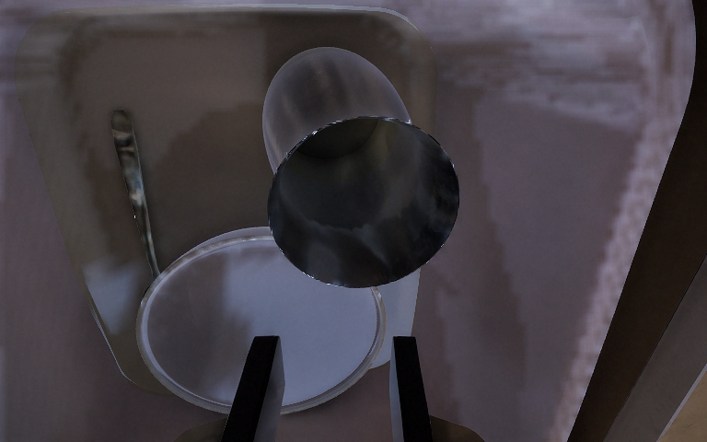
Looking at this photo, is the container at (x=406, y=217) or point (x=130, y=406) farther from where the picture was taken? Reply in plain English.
Of the container at (x=406, y=217) and point (x=130, y=406), the one sitting further away is point (x=130, y=406).
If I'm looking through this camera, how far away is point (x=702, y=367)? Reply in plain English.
Along the camera's viewing axis, point (x=702, y=367) is 16 cm out.
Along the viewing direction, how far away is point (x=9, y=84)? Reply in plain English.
Along the camera's viewing axis, point (x=9, y=84) is 23 cm out.
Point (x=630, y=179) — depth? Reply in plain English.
From the viewpoint of this photo, point (x=630, y=179) is 15 cm away.
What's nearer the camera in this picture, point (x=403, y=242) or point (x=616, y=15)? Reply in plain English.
Of point (x=403, y=242) and point (x=616, y=15), the lower depth value goes to point (x=616, y=15).
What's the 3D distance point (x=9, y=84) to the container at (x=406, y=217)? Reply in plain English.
Straight-line distance, point (x=9, y=84) to the container at (x=406, y=217): 22 cm.
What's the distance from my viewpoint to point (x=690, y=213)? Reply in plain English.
Looking through the camera, point (x=690, y=213) is about 17 cm away.
